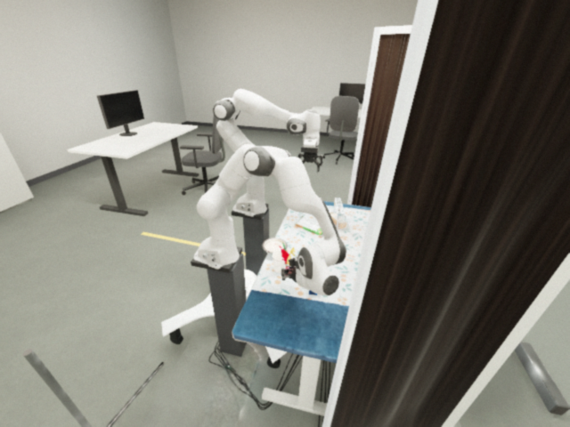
Depth order question: does the surface at [351, 243] come after the surface at [342, 284] going away from the camera? Answer yes or no. -> yes
Depth estimate for the surface at [240, 151], please. Measure in m. -> 1.01
What's the depth of the surface at [231, 116] in this frame in m? -> 1.42
What's the distance from my viewpoint to the surface at [215, 113] in m? -> 1.40
Figure out whether the surface at [289, 173] or the surface at [210, 269] is nearer the camera. -> surface at [289, 173]
